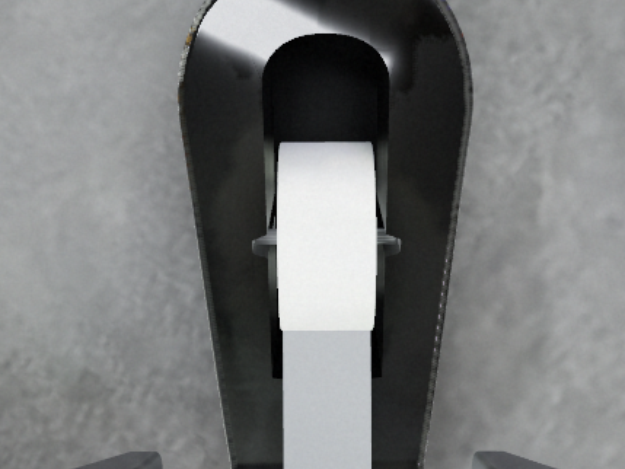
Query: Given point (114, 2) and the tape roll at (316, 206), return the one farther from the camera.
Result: point (114, 2)
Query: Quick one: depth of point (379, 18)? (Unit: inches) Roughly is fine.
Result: around 8 in
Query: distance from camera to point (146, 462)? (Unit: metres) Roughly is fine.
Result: around 0.13 m
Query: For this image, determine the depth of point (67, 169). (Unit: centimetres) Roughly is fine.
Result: around 27 cm
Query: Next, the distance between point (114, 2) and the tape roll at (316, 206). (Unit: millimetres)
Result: around 88 mm
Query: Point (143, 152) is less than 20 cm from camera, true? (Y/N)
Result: N
